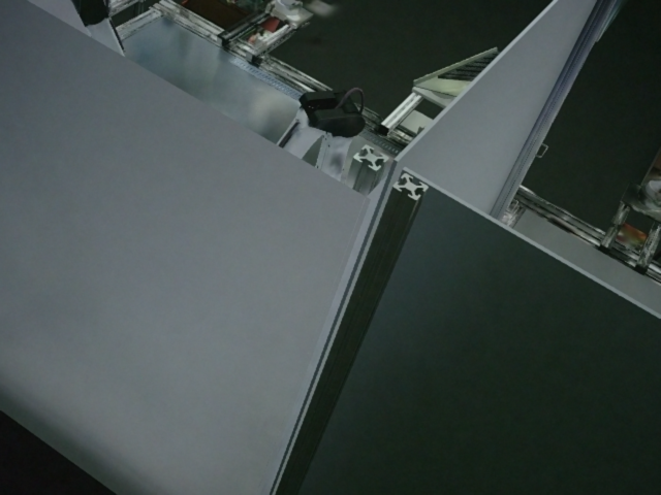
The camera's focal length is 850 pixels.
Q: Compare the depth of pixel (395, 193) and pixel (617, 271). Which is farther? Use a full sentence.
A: Comparing pixel (617, 271) and pixel (395, 193), the more distant object is pixel (617, 271).
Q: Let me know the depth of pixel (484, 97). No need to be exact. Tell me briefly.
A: Pixel (484, 97) lies at roughly 1.18 m from the camera.
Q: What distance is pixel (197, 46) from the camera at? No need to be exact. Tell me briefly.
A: Judging by eye, pixel (197, 46) is 2.58 m from the camera.
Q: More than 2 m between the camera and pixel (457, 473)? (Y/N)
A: N.
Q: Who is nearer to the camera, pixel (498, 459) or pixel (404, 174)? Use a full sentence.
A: Of pixel (498, 459) and pixel (404, 174), nearest the camera position is pixel (404, 174).
